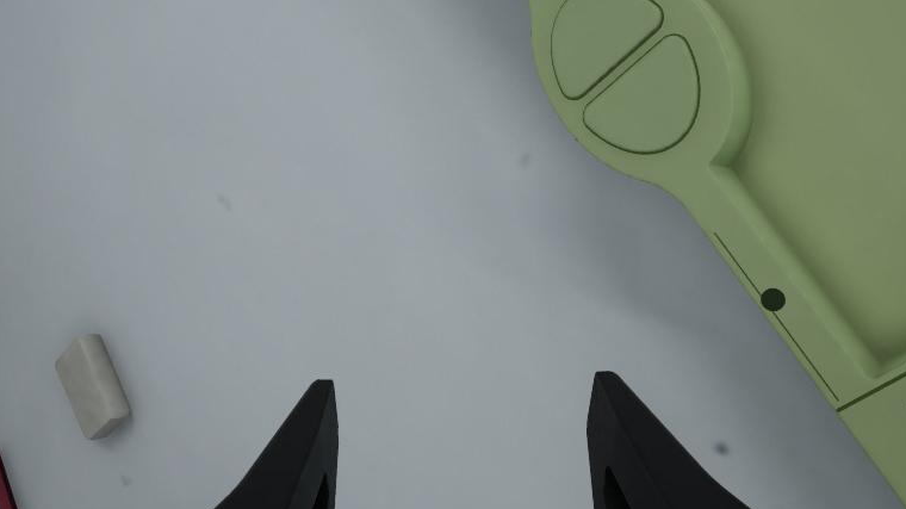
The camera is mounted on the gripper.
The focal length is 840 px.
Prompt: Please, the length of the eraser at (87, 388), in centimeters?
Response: approx. 4.0 cm

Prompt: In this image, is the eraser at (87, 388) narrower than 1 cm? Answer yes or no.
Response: no

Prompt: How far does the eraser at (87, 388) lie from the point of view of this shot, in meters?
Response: approx. 0.333 m

